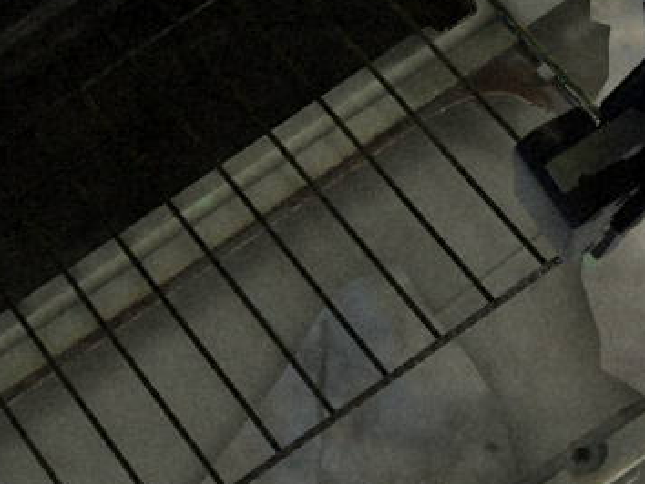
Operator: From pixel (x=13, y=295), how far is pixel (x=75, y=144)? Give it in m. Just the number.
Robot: 0.063
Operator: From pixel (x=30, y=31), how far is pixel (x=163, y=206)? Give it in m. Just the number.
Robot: 0.096
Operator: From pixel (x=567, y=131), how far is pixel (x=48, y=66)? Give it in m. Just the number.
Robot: 0.321
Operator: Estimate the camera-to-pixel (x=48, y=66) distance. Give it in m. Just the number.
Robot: 0.865
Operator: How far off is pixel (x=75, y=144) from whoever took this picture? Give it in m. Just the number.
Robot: 0.844
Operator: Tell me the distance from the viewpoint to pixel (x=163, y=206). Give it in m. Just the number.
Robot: 0.805
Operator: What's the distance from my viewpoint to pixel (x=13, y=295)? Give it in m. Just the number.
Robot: 0.818
